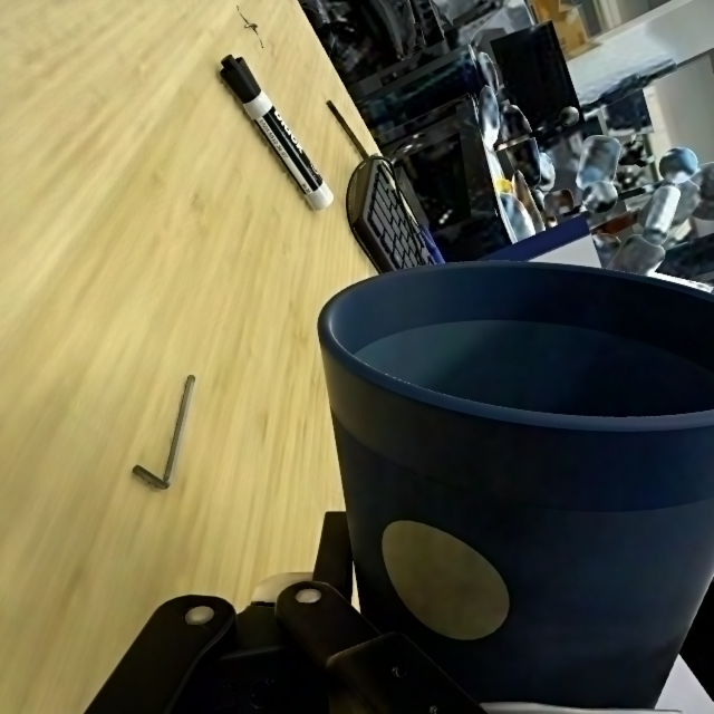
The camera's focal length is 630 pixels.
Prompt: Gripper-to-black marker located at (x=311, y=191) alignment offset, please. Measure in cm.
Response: 8 cm left / 11 cm up

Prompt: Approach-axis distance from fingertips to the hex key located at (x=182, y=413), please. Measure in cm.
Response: 8 cm

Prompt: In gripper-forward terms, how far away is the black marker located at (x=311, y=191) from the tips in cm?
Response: 32 cm

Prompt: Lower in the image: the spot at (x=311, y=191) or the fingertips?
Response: the fingertips

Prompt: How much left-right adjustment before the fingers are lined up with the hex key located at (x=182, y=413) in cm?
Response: 11 cm left

